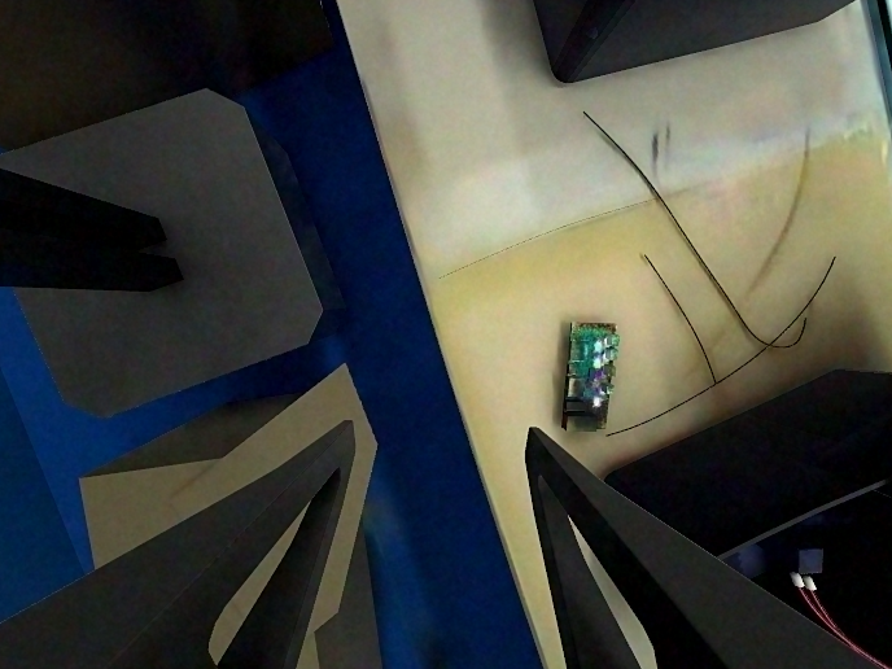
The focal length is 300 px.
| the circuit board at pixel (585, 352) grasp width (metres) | 0.034 |
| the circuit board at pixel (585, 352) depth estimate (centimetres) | 20.8 |
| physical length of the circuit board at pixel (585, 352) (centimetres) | 7.7 |
